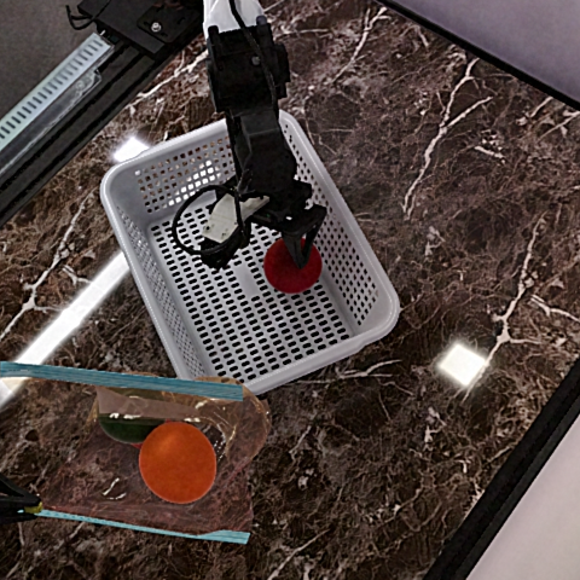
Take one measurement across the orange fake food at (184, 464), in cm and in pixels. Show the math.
Real size ≈ 7.4 cm
Opposite edges: (138, 464), (215, 464)
Size in the image = 215 - 138 = 77 px
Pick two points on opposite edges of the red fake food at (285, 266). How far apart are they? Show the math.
Real size ≈ 7.3 cm
Opposite edges: (263, 262), (321, 273)
Size in the image = √((321 - 263)² + (273 - 262)²) = 59 px
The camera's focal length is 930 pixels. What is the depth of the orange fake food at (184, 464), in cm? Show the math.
Depth = focal length · real size / size in the image = 930 · 7.4 / 77 = 89.4 cm
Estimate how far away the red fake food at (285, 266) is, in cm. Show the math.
Depth = focal length · real size / size in the image = 930 · 7.3 / 59 = 115.1 cm
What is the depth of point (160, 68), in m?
1.369
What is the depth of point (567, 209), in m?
1.220
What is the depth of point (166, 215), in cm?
124.7
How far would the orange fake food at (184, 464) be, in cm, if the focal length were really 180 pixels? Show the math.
Depth = focal length · real size / size in the image = 180 · 7.4 / 77 = 17.3 cm
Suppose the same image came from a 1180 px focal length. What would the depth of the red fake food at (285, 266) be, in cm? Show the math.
Depth = focal length · real size / size in the image = 1180 · 7.3 / 59 = 146.0 cm
